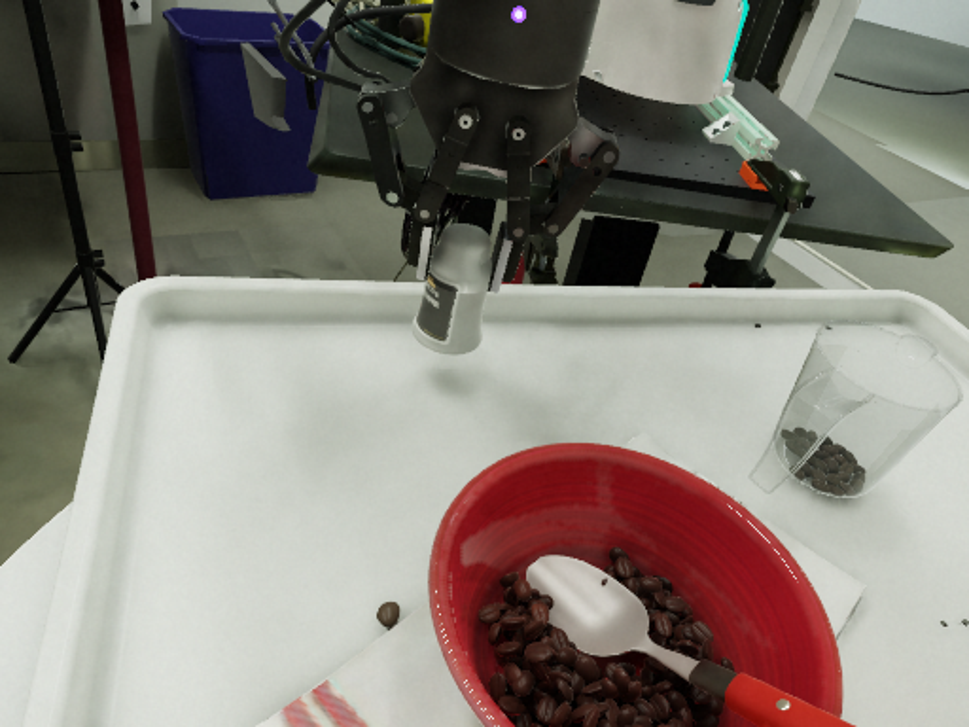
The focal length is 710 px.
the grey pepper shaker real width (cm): 3.6
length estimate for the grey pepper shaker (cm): 7.7
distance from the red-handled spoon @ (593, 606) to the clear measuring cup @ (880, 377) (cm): 25.2
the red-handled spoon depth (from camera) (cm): 32.8
